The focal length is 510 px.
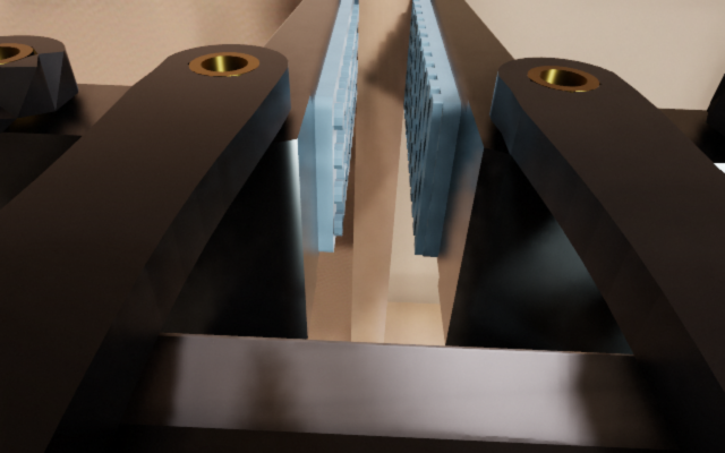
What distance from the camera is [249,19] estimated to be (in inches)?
6.32

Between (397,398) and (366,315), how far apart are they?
12.5 cm

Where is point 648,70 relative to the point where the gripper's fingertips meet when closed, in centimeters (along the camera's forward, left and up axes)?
(2.8, -7.2, 0.3)

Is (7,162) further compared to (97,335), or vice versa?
(7,162)

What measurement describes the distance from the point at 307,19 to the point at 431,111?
0.031m

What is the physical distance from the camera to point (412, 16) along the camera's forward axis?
92 mm

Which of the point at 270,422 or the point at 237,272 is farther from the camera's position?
the point at 237,272

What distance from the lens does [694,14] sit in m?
0.125

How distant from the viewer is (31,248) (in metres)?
0.024

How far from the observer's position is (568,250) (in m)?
0.048

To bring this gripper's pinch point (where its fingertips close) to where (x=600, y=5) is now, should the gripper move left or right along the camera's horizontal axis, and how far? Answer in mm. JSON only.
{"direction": "right", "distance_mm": 55}

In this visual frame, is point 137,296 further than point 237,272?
No

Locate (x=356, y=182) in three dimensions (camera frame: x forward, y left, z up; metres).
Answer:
(0.120, 0.001, 0.010)

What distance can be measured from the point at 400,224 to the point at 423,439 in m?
0.148

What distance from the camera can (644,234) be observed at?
2.6 centimetres

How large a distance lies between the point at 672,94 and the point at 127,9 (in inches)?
6.46

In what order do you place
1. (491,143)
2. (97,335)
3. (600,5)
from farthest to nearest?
(600,5) → (491,143) → (97,335)

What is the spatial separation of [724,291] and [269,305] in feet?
0.135

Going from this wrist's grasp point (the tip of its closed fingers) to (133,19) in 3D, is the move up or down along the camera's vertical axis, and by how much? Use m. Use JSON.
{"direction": "up", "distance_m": 0.027}

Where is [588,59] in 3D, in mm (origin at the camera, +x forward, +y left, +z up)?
(133, -60, 44)

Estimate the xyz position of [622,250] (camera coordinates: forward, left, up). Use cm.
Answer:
(2.6, -1.3, -0.1)

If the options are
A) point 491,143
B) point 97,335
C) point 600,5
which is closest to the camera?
point 97,335

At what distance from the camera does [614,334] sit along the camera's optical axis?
55mm

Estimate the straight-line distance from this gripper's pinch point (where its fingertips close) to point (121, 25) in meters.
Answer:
0.103

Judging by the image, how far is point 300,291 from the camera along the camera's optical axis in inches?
2.11

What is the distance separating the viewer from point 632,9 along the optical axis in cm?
12.5
